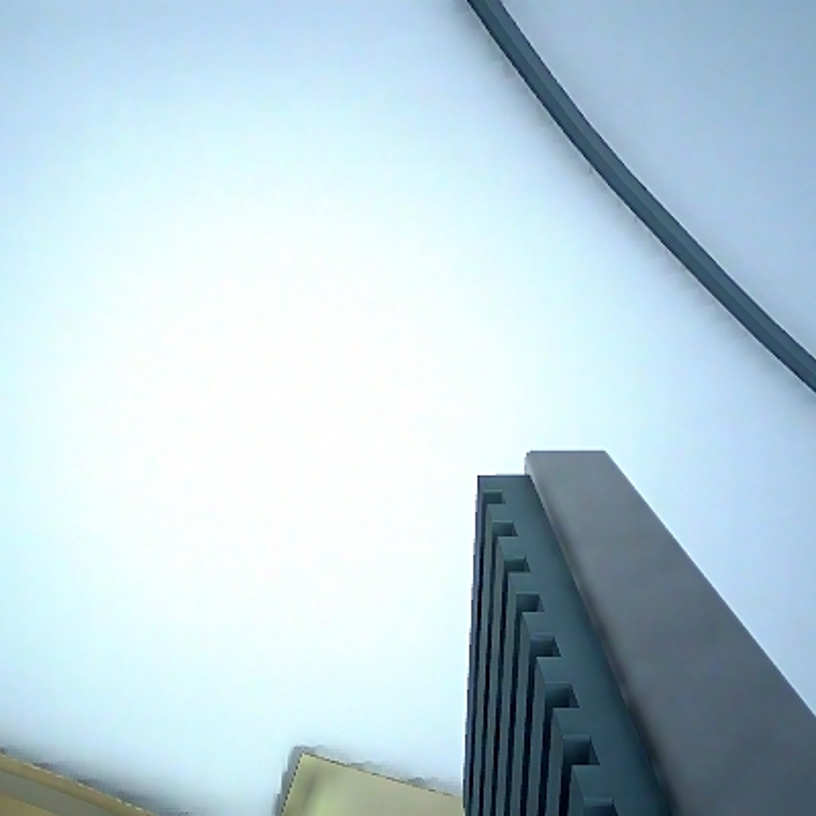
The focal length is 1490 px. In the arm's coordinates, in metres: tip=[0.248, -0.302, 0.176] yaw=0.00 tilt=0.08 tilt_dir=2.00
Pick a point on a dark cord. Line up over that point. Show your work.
Dark cord: pixel (680, 239)
Where the gripper would land: (225, 316)
Offset right in the picture ≈ 0.054 m
Offset up in the picture ≈ 0.011 m
Picture right, in the arm's axes = (cos(yaw), sin(yaw)) = (cos(0.00), sin(0.00)) = (1.000, 0.000)
Picture up, in the arm's axes = (-sin(yaw), cos(yaw)) = (0.000, 1.000)
Move = offset right * picture right + offset up * picture up = 0.054 * (1.000, 0.000) + 0.011 * (0.000, 1.000) = (0.054, 0.011) m
Target = tip + move = (0.248, -0.302) + (0.054, 0.011) = (0.302, -0.291) m
Length of the move = sqrt(0.054^2 + 0.011^2) = 0.055 m
Lined up before the move (within 0.02 m)? 0.055 >= 0.02, so no
